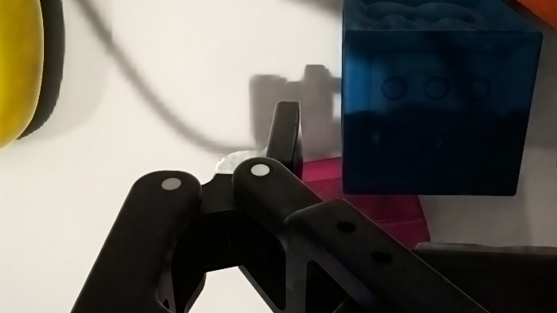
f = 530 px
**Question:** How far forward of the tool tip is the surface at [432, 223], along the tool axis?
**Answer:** 40 millimeters

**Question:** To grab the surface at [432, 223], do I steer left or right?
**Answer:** Right

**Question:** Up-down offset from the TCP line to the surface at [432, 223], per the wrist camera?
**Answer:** Down: 73 millimeters

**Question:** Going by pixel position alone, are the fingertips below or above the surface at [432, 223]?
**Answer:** Above

